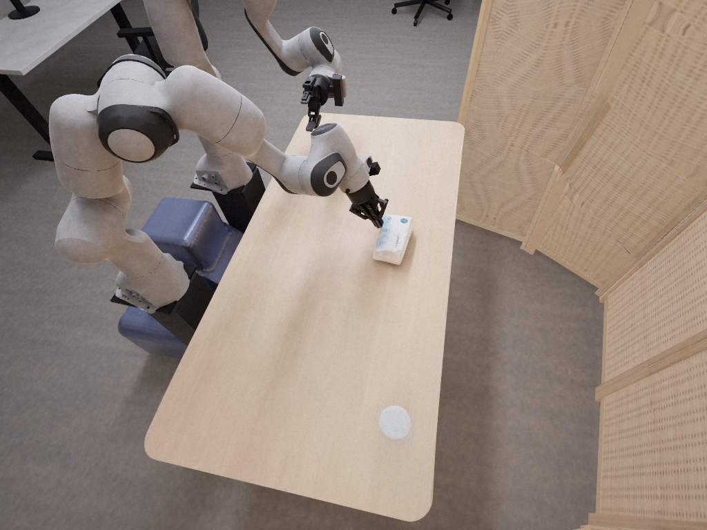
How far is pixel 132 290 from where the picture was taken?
1.036m

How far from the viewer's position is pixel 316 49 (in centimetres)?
111.7

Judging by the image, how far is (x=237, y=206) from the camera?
4.630 ft

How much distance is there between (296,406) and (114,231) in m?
0.590

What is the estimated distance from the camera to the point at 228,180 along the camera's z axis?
4.277 ft

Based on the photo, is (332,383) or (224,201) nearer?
(332,383)

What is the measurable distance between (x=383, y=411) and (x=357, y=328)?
22.8cm

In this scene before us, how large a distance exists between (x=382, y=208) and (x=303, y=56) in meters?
0.573

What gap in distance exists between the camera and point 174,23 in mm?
899

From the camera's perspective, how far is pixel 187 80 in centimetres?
60.5

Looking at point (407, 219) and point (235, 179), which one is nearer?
point (407, 219)

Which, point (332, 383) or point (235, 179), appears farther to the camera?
point (235, 179)

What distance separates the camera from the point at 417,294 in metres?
1.049

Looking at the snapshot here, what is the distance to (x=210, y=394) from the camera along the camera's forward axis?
921 mm

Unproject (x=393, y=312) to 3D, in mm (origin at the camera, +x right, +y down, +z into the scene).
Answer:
(113, 135, 1021)

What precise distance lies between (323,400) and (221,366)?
295 millimetres

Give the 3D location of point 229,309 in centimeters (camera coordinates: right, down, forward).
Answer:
(-36.6, 13.1, 105.7)
